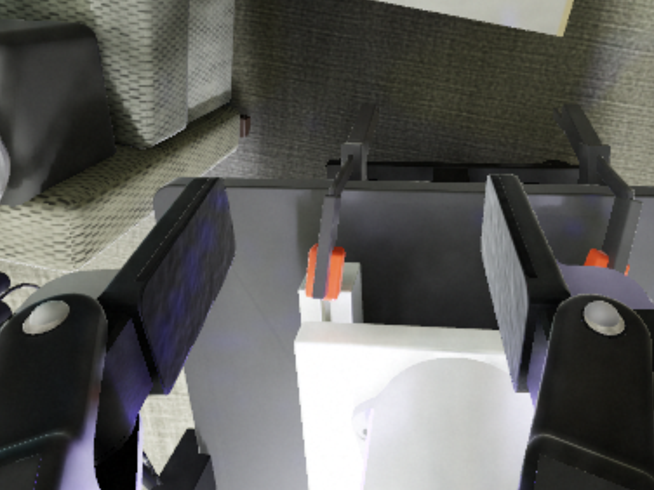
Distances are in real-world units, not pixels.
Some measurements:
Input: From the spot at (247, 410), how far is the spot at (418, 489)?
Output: around 317 mm
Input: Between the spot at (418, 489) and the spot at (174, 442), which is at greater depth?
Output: the spot at (174, 442)
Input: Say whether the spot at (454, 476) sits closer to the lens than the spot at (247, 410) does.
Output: yep
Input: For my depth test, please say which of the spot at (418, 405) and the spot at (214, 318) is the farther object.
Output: the spot at (214, 318)
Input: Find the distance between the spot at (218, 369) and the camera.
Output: around 616 mm
